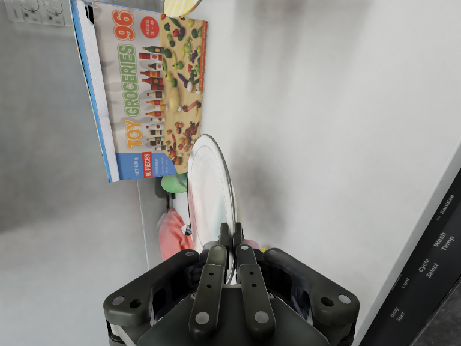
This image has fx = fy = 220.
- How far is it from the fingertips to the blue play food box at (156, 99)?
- 0.282m.
